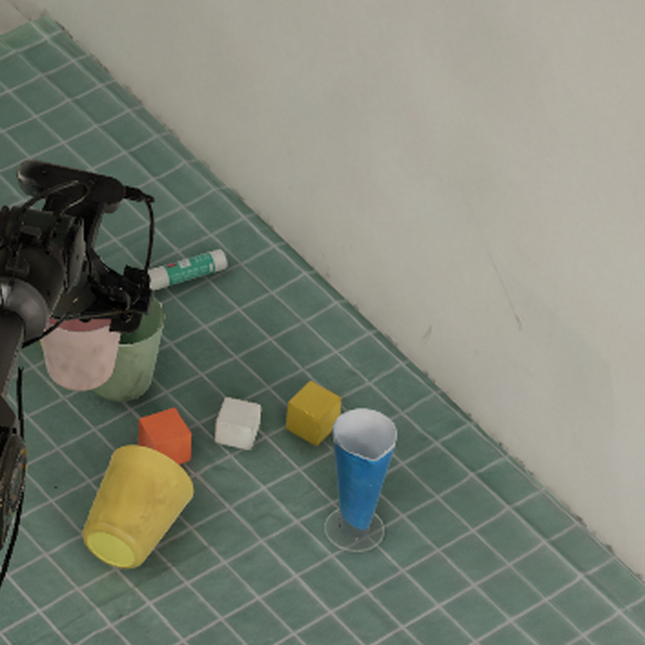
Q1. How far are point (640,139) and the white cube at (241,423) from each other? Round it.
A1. ~0.5 m

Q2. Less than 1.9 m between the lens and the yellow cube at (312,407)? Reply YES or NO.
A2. NO

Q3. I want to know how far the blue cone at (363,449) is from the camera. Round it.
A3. ~2.5 m

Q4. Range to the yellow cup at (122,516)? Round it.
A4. ~2.4 m

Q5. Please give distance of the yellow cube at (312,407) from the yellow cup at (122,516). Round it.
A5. ~0.2 m

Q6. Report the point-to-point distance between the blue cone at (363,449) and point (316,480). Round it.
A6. ~0.1 m

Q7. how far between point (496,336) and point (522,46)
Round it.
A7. ~0.3 m

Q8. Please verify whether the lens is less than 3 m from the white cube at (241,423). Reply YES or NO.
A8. YES

